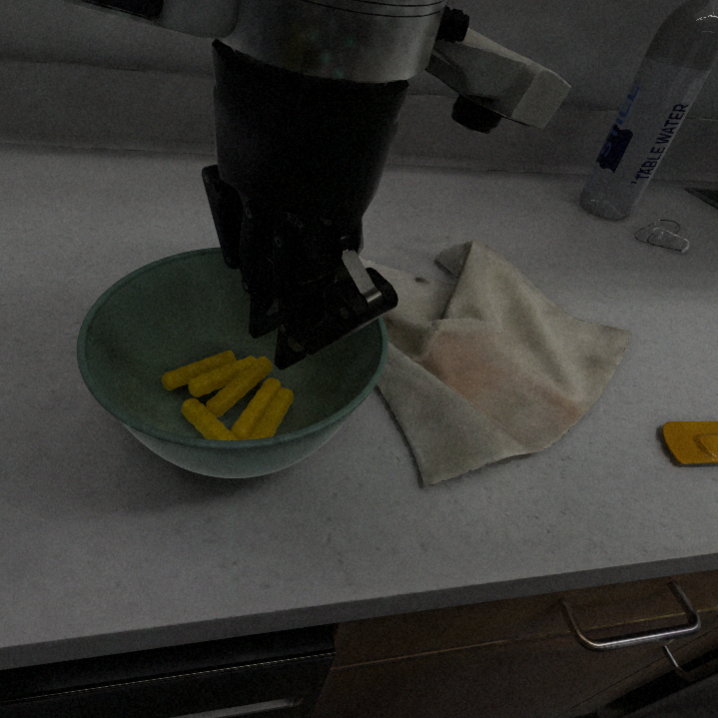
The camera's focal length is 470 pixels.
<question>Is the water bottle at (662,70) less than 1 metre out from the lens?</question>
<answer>yes</answer>
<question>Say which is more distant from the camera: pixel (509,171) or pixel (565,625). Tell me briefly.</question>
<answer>Pixel (509,171) is farther.</answer>
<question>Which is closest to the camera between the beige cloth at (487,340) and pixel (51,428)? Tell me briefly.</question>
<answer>Pixel (51,428) is the nearer one.</answer>
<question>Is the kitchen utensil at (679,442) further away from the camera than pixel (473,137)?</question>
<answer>no</answer>
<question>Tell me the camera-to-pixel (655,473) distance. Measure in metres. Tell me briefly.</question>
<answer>Roughly 0.345 metres from the viewpoint.</answer>
